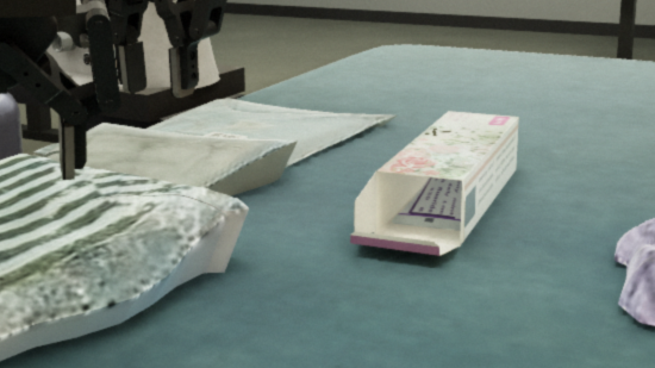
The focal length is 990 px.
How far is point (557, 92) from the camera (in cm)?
108.3
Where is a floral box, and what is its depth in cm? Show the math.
Position in the image: (460, 156)
Endpoints: (397, 153), (482, 215)
Apparent size = sqrt((482 - 397)^2 + (215 - 153)^2) = 105 px
Physical size: about 7.1 cm
Depth = focal length * physical size / apparent size = 990 * 7.1 / 105 = 66.9 cm
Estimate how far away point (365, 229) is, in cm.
64.0
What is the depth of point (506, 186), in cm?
75.6
